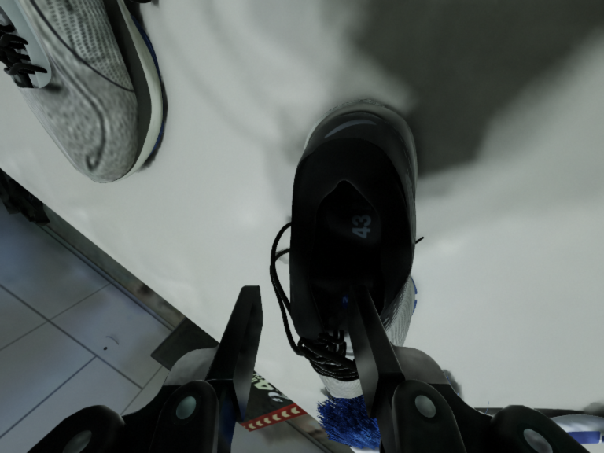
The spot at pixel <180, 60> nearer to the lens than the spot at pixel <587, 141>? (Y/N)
N

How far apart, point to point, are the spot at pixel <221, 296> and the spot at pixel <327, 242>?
approximately 7.5 inches

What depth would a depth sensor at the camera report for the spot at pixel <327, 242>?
approximately 7.1 inches

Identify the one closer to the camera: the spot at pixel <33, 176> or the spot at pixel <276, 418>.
the spot at pixel <33, 176>

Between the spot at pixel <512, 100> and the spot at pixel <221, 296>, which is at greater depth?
the spot at pixel <221, 296>

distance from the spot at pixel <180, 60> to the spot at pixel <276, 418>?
approximately 59.1 inches

